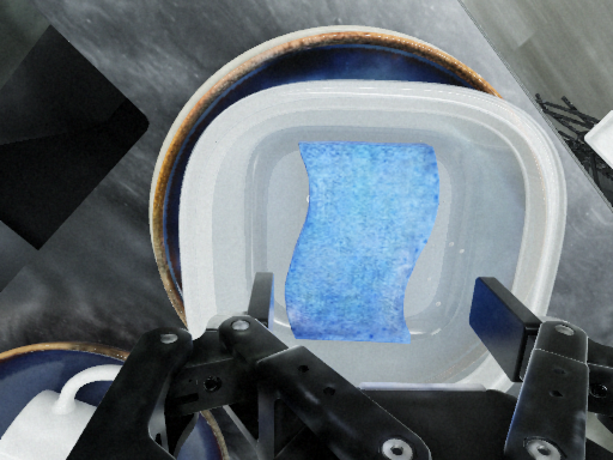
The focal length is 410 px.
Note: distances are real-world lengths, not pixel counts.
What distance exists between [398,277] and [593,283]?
0.539ft

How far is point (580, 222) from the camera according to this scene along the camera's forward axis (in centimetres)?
27.6

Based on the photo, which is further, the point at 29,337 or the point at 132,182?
the point at 29,337

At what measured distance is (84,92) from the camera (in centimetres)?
77.4

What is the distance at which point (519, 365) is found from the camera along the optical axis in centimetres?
13.0

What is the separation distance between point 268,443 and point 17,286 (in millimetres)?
280

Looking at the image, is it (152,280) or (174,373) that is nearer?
(174,373)

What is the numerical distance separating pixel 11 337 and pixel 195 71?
0.798 feet

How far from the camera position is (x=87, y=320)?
0.305 metres

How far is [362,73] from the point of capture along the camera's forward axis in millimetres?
219

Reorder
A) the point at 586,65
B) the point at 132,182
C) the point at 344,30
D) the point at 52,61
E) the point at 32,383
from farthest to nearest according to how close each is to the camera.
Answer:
the point at 586,65
the point at 52,61
the point at 32,383
the point at 132,182
the point at 344,30

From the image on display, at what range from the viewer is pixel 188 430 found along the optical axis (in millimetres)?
111

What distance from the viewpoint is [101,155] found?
0.888 m

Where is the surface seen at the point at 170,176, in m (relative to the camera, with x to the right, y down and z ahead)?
(-0.077, -0.030, 0.233)

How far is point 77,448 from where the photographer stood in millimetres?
75

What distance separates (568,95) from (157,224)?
117.3 centimetres

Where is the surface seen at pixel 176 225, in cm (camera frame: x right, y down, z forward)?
(-7.7, -0.2, 24.6)
